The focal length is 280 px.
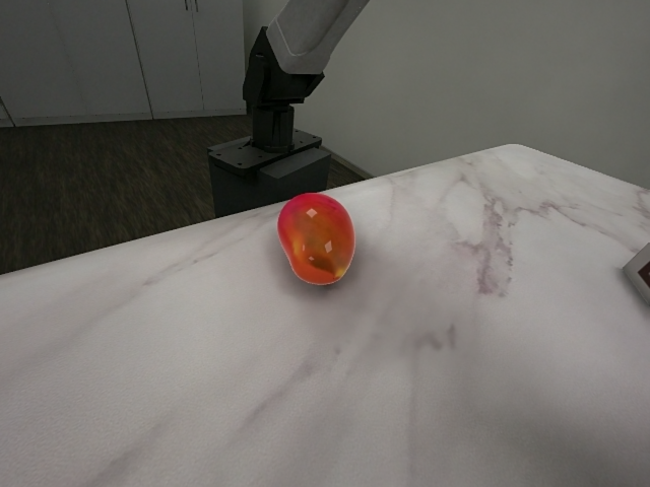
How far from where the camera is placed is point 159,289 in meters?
0.212

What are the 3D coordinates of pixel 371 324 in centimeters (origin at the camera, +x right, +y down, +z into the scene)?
(3.5, 6.1, 21.3)

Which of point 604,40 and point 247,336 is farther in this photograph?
point 604,40

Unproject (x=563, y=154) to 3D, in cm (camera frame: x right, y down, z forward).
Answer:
(101.7, -38.0, 120.9)

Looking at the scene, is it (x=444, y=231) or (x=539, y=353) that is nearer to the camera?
(x=539, y=353)

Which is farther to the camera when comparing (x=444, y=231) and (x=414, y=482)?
(x=444, y=231)

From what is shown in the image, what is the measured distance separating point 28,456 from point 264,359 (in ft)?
0.368

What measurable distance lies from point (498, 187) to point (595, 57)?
111.7 centimetres

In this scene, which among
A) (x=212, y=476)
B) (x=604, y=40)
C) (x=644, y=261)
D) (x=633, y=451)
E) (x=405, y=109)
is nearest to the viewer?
(x=212, y=476)

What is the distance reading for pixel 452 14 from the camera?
4.544 feet

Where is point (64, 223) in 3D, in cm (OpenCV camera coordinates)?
(-122.5, -9.3, 133.0)

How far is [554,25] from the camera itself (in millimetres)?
1116

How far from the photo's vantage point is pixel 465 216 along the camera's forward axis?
14.37 inches

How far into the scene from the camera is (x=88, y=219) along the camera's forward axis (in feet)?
4.514

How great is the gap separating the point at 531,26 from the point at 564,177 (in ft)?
3.509

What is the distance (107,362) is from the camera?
16.6 cm

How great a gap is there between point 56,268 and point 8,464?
0.463 feet

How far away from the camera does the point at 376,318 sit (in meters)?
0.218

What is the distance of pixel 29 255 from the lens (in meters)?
1.156

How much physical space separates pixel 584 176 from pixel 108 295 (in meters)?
0.779

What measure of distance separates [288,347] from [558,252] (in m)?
0.330

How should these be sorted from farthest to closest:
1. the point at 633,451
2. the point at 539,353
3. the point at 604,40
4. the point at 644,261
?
the point at 604,40 → the point at 644,261 → the point at 539,353 → the point at 633,451

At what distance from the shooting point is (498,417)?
0.171m
